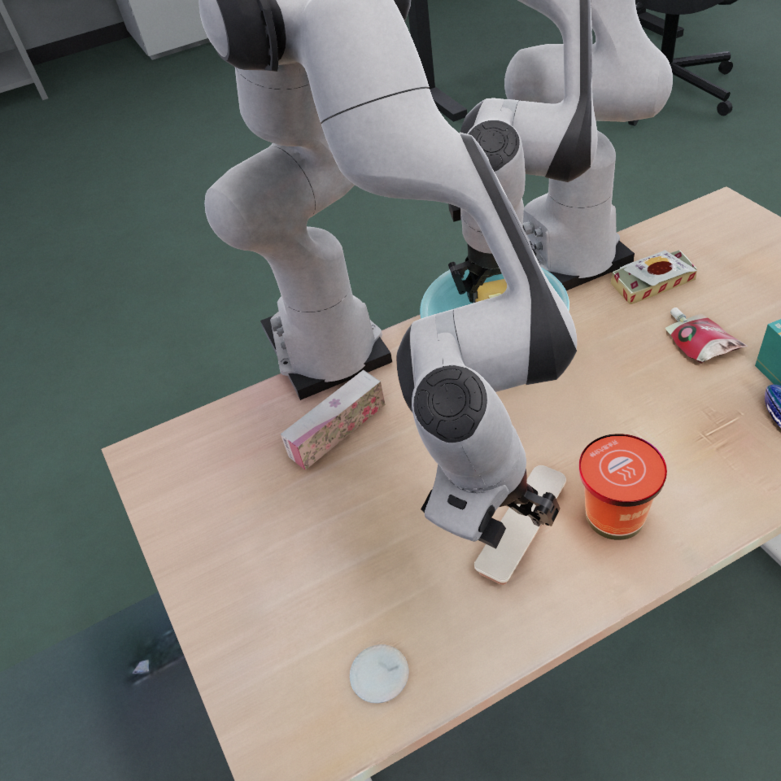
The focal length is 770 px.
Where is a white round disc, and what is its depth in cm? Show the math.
Position in the image: (390, 672)
Edges: (349, 673), (408, 673)
Size in pixels = 408 - 349 = 59 px
Real size ~ 7.3 cm
Depth = focal length * real size / size in pixels = 770 * 7.3 / 59 = 95.3 cm
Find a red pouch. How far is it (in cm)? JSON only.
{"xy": [704, 342], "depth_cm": 124.9}
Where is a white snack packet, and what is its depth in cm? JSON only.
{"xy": [672, 268], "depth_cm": 136.8}
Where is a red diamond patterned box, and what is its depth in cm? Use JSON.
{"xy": [634, 294], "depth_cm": 135.3}
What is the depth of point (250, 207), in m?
1.000
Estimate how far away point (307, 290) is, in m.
1.153
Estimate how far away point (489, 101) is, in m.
1.047
